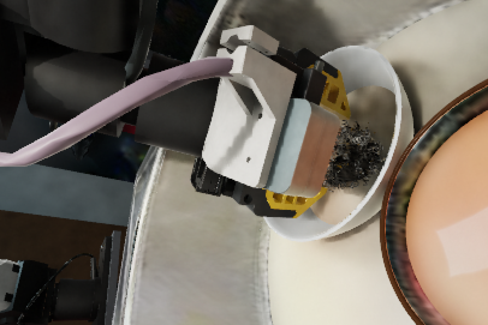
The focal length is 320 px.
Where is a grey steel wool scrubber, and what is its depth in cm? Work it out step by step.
Pixel: (355, 167)
Edges: (348, 188), (366, 127)
Apparent span = sqrt((366 - 348)**2 + (188 - 127)**2) = 64 px
Actual span ~ 4.4 cm
Depth = focal length * actual span / apparent span = 320 * 4.4 / 64 = 22.0 cm
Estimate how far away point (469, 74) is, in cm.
16.7
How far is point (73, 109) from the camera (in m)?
0.178
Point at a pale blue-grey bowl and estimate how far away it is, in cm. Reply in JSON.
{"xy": [364, 61], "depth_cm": 21.5}
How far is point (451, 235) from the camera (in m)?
0.149
